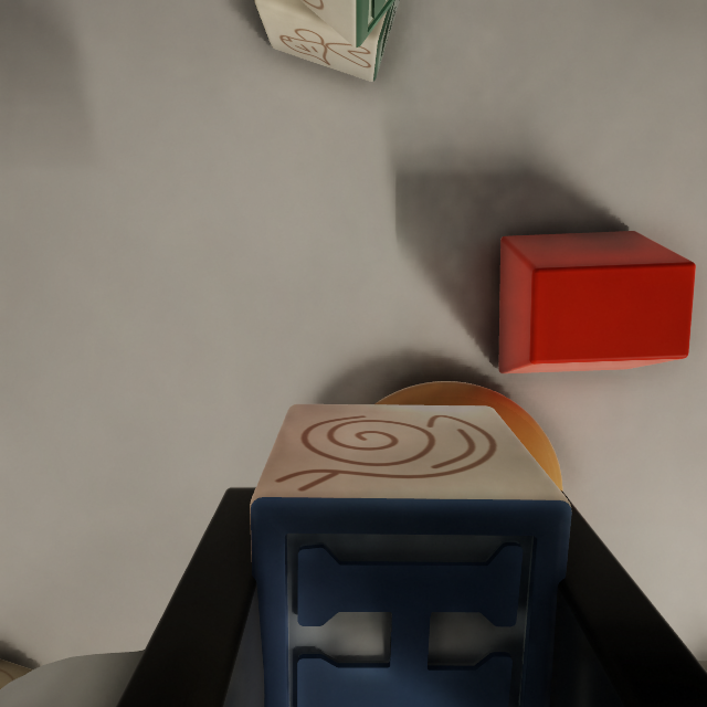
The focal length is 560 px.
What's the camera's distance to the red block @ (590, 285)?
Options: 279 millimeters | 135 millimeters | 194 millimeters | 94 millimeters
135 millimeters
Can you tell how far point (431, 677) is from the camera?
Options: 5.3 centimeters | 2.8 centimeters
5.3 centimeters
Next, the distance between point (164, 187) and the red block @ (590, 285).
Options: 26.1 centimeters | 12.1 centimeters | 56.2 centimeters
12.1 centimeters
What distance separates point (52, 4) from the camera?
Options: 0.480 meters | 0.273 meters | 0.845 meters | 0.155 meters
0.155 meters
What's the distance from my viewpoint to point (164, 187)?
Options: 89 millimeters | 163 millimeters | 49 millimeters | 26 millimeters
163 millimeters
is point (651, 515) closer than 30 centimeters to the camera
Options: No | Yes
Yes
